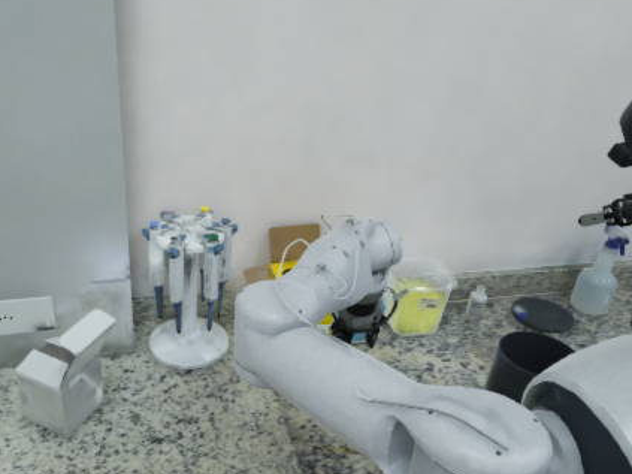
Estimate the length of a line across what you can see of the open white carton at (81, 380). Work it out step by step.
Actual size ≈ 14.4 cm
Opposite edges: (46, 344), (102, 401)
Apparent size = √((102 − 46)² + (401 − 344)²) = 80 px
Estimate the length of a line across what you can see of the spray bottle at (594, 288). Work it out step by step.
Actual size ≈ 16.0 cm
Opposite edges: (584, 314), (609, 252)
Apparent size = √((609 − 584)² + (314 − 252)²) = 67 px
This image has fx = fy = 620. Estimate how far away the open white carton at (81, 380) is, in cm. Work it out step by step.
Distance from the camera = focal length × actual size / apparent size = 620 × 14.4 / 80 = 111.6 cm
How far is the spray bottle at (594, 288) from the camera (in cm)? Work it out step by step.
Distance from the camera = focal length × actual size / apparent size = 620 × 16.0 / 67 = 148.1 cm
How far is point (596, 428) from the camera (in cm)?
54.3
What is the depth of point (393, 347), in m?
1.360
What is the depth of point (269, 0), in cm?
110.5
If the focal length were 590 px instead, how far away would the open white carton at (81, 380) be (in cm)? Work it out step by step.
Distance from the camera = focal length × actual size / apparent size = 590 × 14.4 / 80 = 106.2 cm
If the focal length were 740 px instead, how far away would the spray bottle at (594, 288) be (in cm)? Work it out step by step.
Distance from the camera = focal length × actual size / apparent size = 740 × 16.0 / 67 = 176.7 cm
